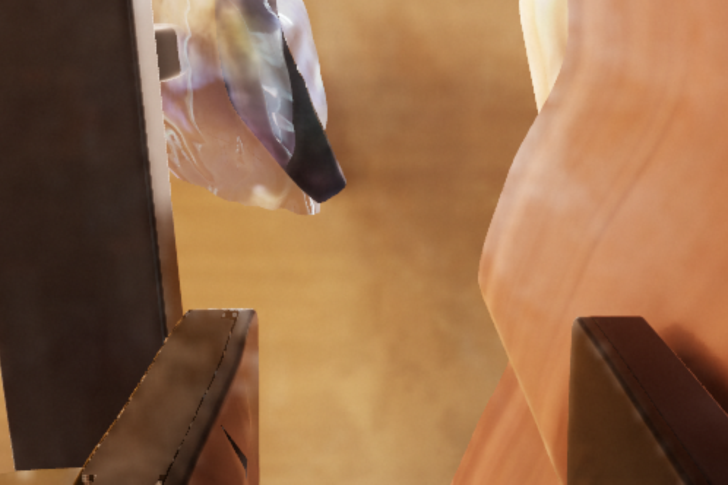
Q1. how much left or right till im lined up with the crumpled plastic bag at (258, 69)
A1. left by 0.062 m

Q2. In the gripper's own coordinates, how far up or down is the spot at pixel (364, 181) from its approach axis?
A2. down by 0.056 m

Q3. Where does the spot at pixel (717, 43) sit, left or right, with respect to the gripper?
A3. right

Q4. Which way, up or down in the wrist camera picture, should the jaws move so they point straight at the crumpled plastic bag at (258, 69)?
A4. up

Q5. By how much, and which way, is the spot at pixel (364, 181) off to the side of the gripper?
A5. left by 0.013 m

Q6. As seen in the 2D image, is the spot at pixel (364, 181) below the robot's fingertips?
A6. no

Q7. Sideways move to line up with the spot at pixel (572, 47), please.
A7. right by 0.030 m

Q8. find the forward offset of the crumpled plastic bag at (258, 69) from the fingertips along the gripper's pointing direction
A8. about 0.320 m

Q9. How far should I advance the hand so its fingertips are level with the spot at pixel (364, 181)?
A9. about 0.379 m

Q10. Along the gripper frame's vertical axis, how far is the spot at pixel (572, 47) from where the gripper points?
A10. up by 0.033 m

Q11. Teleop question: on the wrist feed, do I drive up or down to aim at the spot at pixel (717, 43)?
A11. up

